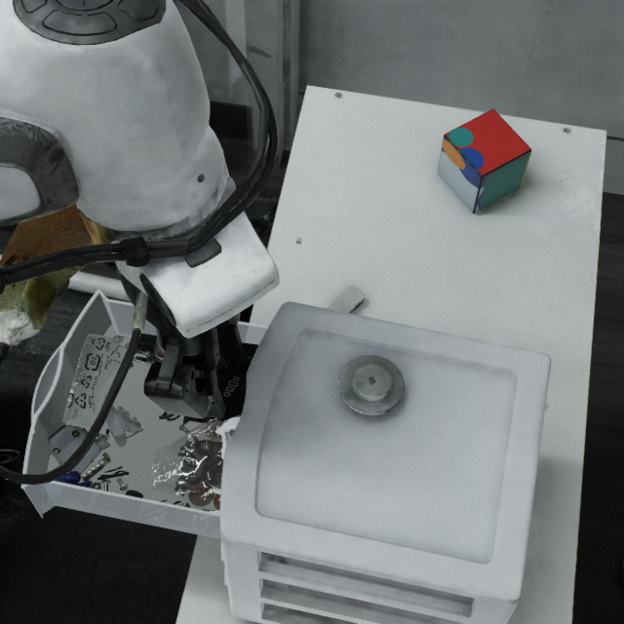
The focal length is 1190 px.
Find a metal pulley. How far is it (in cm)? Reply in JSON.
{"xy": [380, 394], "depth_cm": 79.0}
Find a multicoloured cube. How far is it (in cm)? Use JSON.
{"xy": [497, 156], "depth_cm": 106.1}
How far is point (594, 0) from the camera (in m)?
1.883
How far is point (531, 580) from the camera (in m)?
0.921
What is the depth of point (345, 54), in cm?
208.2
